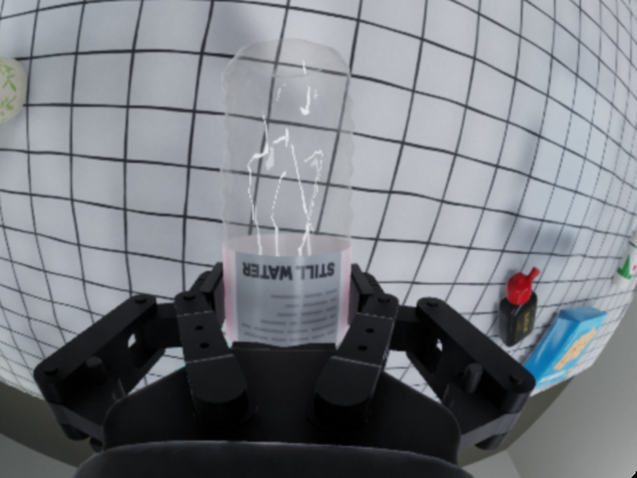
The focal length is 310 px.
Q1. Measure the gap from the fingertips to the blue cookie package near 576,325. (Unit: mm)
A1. The gap is 422 millimeters.

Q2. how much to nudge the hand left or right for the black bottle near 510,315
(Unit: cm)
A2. Probably 23.2 centimeters right.

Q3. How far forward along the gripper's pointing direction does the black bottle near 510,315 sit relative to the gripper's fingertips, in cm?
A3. Something like 8.2 centimeters.

